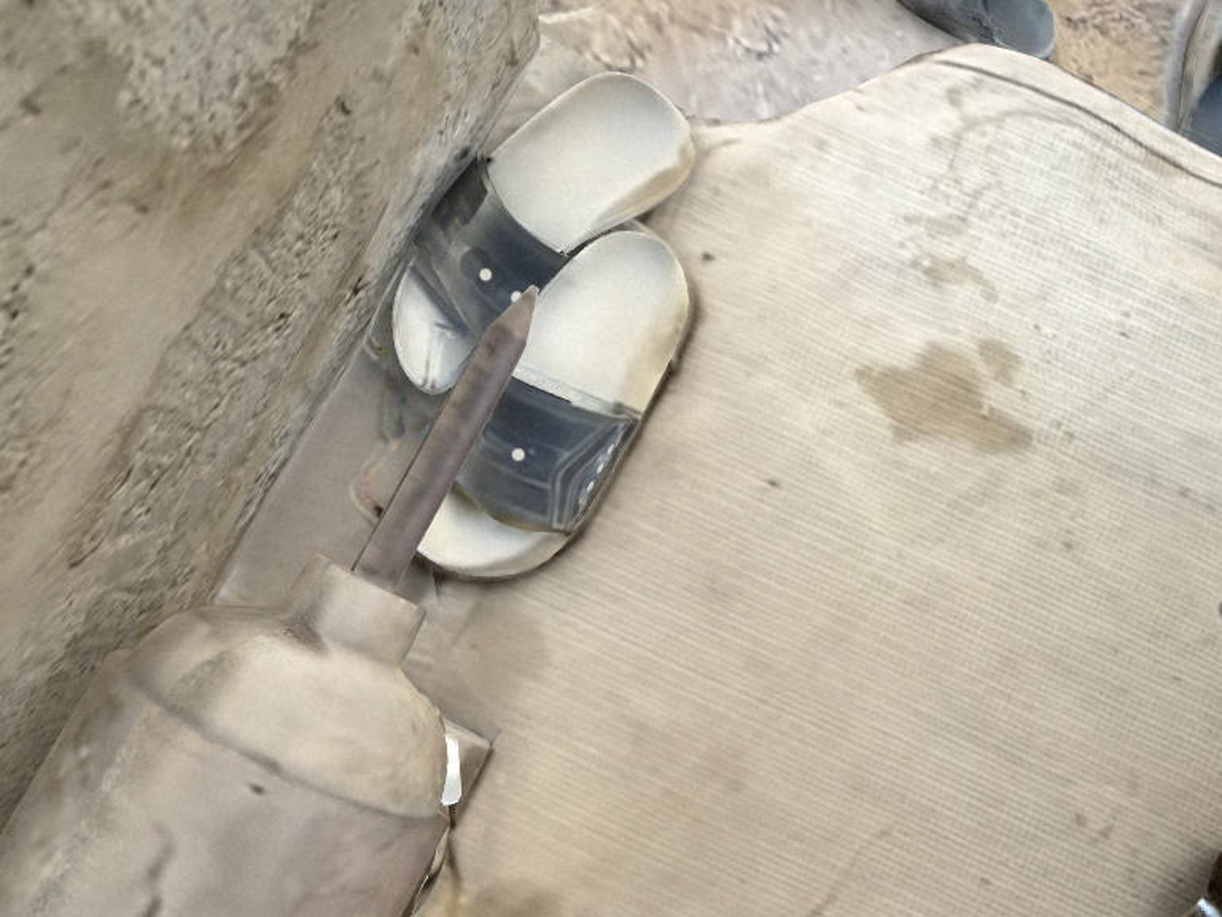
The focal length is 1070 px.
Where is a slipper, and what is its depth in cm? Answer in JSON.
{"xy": [622, 156], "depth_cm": 66.3}
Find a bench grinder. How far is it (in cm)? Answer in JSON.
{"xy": [140, 807], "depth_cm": 38.3}
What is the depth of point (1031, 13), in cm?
101.7
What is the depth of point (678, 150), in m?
0.67
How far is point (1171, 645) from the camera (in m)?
0.65
